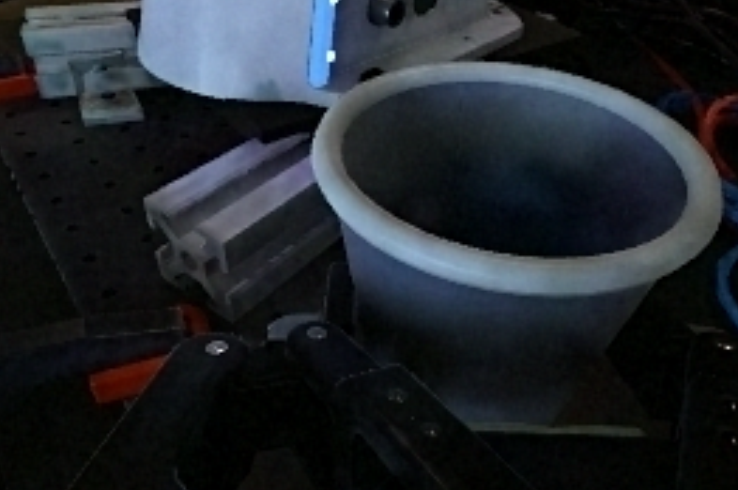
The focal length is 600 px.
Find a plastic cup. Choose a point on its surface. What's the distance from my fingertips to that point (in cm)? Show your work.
Where the fingertips would meet: at (475, 287), depth ≈ 17.1 cm
Plastic cup: at (522, 277), depth ≈ 9.9 cm
Ahead = object depth - fingertip depth = 9.9 - 17.1 = -7.2 cm
Right of the fingertips ≈ -0.4 cm
Down from the fingertips ≈ -1.0 cm
Straight-line distance = √(ahead² + right² + down²) = √((-7.2)² + (-0.4)² + (-1.0)²) = 7.3 cm
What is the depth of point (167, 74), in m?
0.29
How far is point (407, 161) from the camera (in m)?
0.17
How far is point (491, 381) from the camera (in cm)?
12.9
